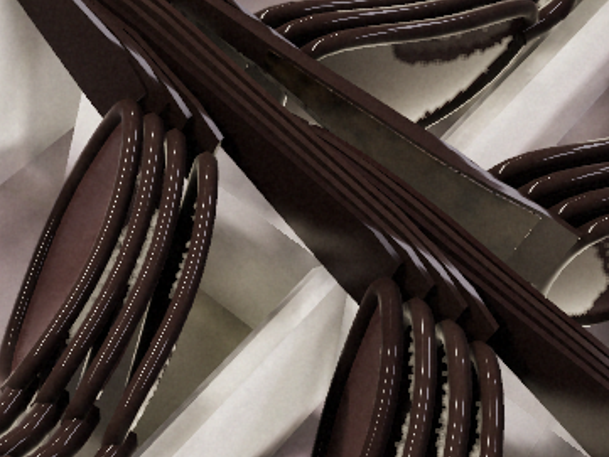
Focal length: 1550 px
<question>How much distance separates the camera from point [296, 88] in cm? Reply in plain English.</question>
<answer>I'd estimate 30.8cm.</answer>
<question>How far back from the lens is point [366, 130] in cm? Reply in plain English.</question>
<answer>Roughly 30.5cm.</answer>
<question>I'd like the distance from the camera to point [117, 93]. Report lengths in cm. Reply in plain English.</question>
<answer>Maybe 31.1cm.</answer>
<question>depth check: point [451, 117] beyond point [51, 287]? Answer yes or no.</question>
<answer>Yes.</answer>
